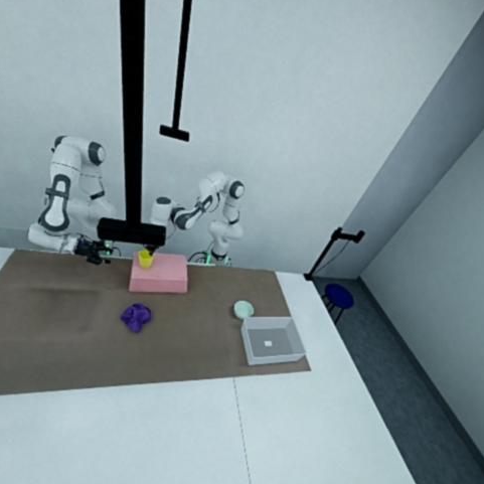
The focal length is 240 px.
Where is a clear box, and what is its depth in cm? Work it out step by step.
Location: (263, 342)
Endpoints: (243, 341), (300, 336)
Size in the image = sqrt((300 - 243)^2 + (341 - 336)^2) = 57 px
Physical size: about 33.7 cm
Depth = focal length * physical size / size in the image = 240 * 33.7 / 57 = 141.9 cm
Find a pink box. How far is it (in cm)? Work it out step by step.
Location: (171, 280)
Endpoints: (157, 291), (158, 253)
Size in the image = sqrt((158 - 157)^2 + (291 - 253)^2) = 38 px
Physical size: about 24.1 cm
Depth = focal length * physical size / size in the image = 240 * 24.1 / 38 = 152.2 cm
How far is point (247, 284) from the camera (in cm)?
171.2
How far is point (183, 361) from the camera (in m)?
1.19
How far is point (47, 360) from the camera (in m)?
1.01
